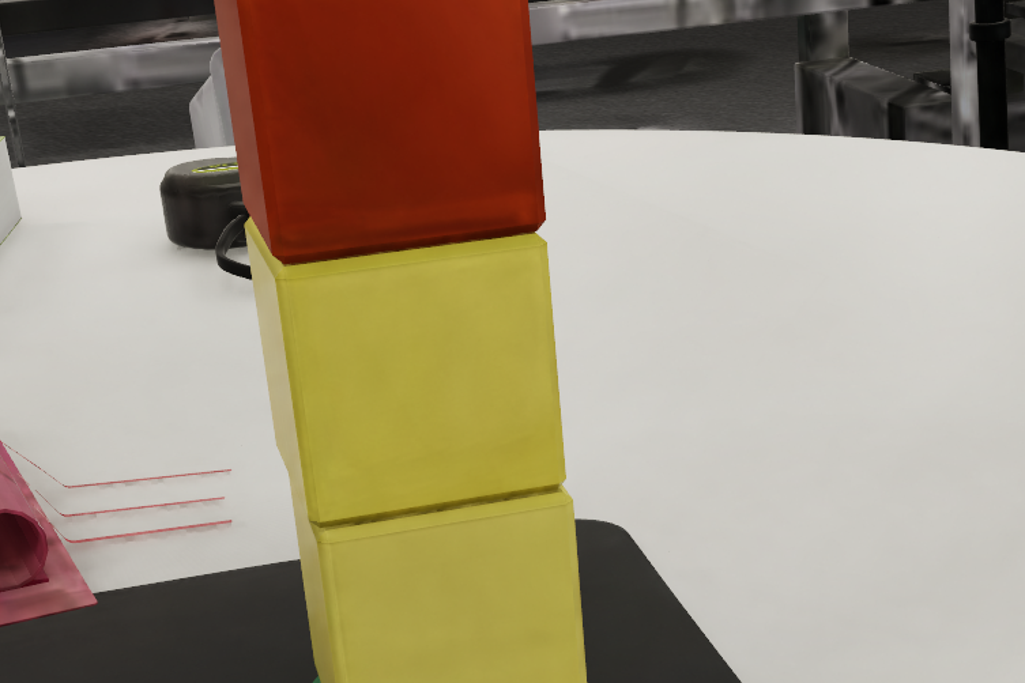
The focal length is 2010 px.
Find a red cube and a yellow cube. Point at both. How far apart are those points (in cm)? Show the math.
Red cube: pixel (372, 41), depth ≈ 34.2 cm
Yellow cube: pixel (485, 604), depth ≈ 38.7 cm
Difference in the image plane ≈ 9.7 cm
Depth difference = 38.7 − 34.2 = 4.5 cm
Straight-line distance = √(difference in the image plane² + depth difference²) = √(9.7² + 4.5²) = 10.7 cm
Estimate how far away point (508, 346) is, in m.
0.369
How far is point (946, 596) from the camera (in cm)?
57.6
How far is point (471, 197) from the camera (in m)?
0.357
